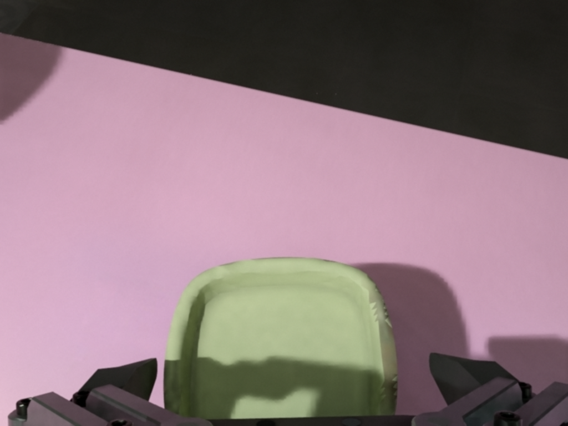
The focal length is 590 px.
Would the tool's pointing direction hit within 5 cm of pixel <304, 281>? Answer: Yes.
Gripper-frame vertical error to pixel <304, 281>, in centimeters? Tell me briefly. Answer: Move 2.8 cm up.
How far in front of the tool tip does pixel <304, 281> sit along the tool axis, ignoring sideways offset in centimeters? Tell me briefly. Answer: Close to 0.6 cm.
